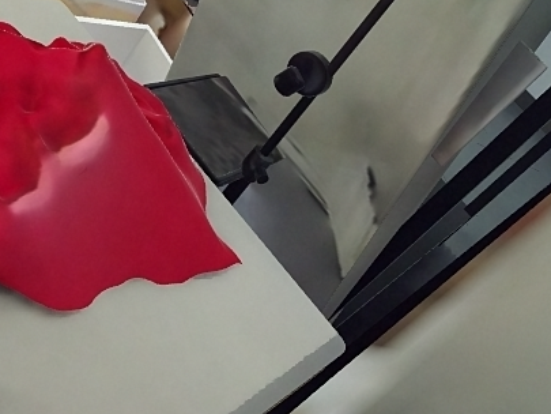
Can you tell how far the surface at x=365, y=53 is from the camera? 1182mm
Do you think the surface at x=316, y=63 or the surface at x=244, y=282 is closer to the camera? the surface at x=244, y=282
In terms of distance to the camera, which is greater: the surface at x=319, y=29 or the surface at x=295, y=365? the surface at x=319, y=29
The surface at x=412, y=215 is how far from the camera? 1463mm
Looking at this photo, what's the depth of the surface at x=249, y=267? 687mm
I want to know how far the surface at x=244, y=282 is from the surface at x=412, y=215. 836mm
